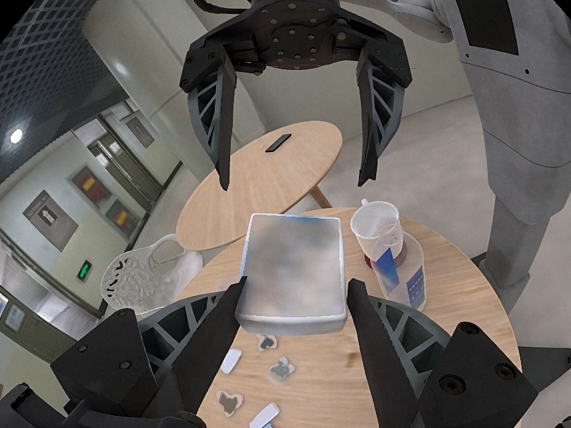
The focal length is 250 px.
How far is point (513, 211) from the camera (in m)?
0.29
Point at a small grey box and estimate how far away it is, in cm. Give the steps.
Pixel: (285, 279)
Opposite edges: (239, 272), (345, 278)
Apparent span = sqrt((345 - 239)^2 + (278 - 272)^2) = 106 px
Real span ≈ 5.0 cm
Depth = focal length * real span / apparent span = 250 * 5.0 / 106 = 11.8 cm
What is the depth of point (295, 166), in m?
0.94
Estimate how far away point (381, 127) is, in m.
0.12
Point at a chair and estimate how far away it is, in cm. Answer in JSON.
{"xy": [183, 271], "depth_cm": 156.2}
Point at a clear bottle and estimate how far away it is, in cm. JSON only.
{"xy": [403, 256], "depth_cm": 26.3}
